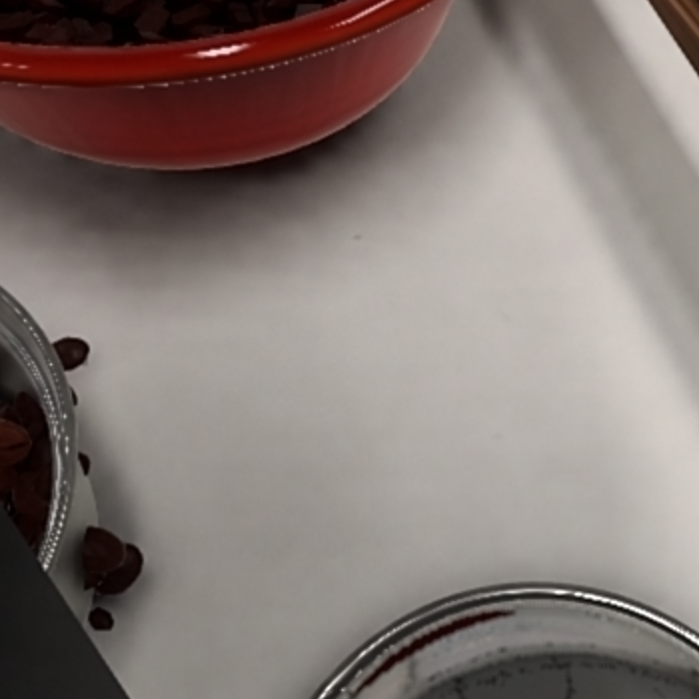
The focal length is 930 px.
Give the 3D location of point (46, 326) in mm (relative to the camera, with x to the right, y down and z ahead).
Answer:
(-61, -5, 199)

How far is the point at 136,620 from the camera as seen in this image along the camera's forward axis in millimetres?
164

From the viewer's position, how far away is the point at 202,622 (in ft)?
0.536

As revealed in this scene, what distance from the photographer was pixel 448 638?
5.93 inches

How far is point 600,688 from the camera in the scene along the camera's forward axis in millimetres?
142

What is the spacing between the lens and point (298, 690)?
156 millimetres

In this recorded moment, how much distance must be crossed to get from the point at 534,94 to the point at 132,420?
127 mm

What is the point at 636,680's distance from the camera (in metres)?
0.143

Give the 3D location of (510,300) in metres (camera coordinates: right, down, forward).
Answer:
(0.035, -0.011, 0.197)

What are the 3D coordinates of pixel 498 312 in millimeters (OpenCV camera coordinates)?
(32, -8, 195)

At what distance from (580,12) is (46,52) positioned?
0.124 meters

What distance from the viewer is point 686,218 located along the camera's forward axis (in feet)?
0.612

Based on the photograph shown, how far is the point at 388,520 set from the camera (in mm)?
171

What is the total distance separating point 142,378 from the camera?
0.627 feet
